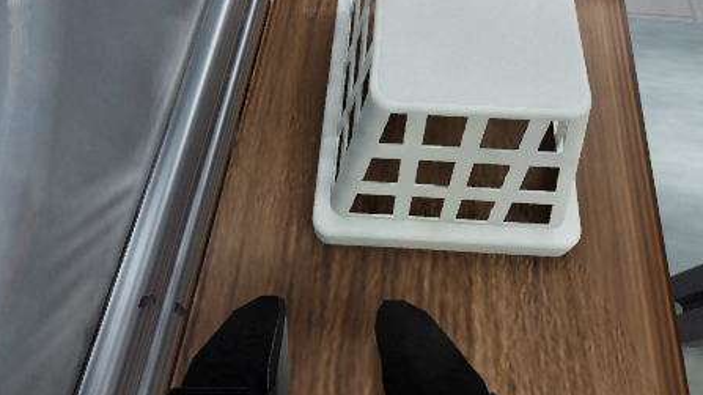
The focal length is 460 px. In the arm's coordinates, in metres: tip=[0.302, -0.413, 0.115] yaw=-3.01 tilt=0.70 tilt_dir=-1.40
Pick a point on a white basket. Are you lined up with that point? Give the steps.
White basket: pixel (482, 19)
Spot straight below the gripper: (337, 353)
Gap right in the image ~ 0.045 m
Gap up in the image ~ 0.088 m
Image right, in the arm's axes = (cos(yaw), sin(yaw)) = (cos(-3.01), sin(-3.01)) = (-0.991, -0.131)
Image up, in the arm's axes = (-sin(yaw), cos(yaw)) = (0.131, -0.991)
Move = gap right * image right + gap up * image up = 0.045 * (-0.991, -0.131) + 0.088 * (0.131, -0.991) = (-0.033, -0.093) m
Target = tip + move = (0.302, -0.413) + (-0.033, -0.093) = (0.269, -0.506) m
Length of the move = sqrt((-0.033)**2 + (-0.093)**2) = 0.099 m
Lined up (within 0.02 m)? 0.099 >= 0.02, so no
